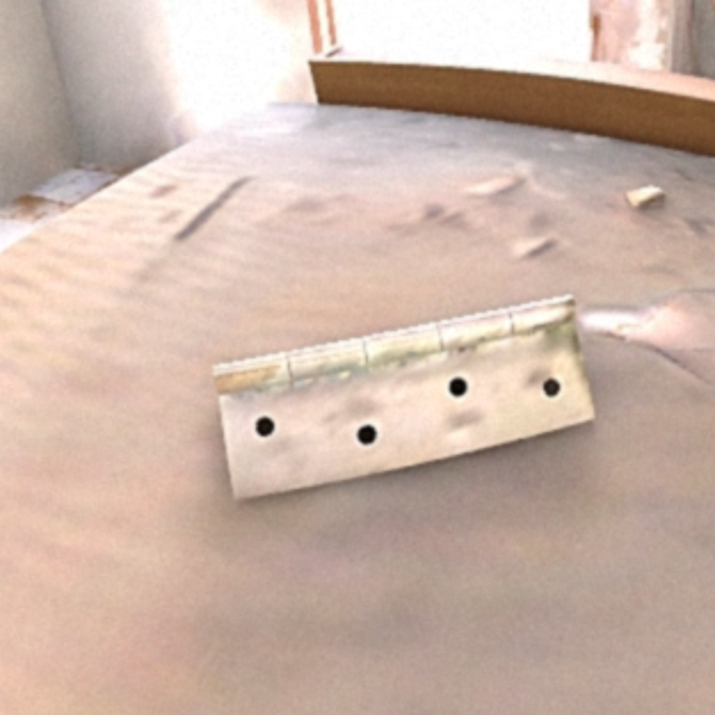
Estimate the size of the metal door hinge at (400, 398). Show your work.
True size ≈ 9.8 cm
Edge pixels: (223, 434), (582, 362)
Size in pixels = √((582 − 223)² + (434 − 362)²) = 366 px
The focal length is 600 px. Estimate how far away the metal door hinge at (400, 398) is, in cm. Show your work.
Depth = focal length × true size / size in pixels = 600 × 9.8 / 366 = 16.1 cm
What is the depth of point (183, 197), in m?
0.309
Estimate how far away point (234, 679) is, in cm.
10.7
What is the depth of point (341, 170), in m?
0.316
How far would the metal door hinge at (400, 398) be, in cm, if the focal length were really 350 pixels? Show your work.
Depth = focal length × true size / size in pixels = 350 × 9.8 / 366 = 9.4 cm
